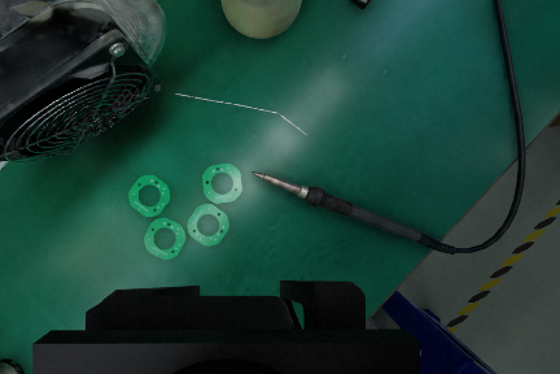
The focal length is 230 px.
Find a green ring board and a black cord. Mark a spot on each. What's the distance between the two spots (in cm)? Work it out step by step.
Green ring board: pixel (132, 198), depth ≈ 24.6 cm
Black cord: pixel (491, 240), depth ≈ 24.0 cm
Gap in the image plane ≈ 37.4 cm
Depth gap = 24.6 − 24.0 = 0.6 cm
Total distance = √(gap in the image plane² + depth gap²) = √(37.4² + 0.6²) = 37.4 cm
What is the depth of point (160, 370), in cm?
6.2
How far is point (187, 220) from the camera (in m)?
0.25
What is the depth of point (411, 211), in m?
0.25
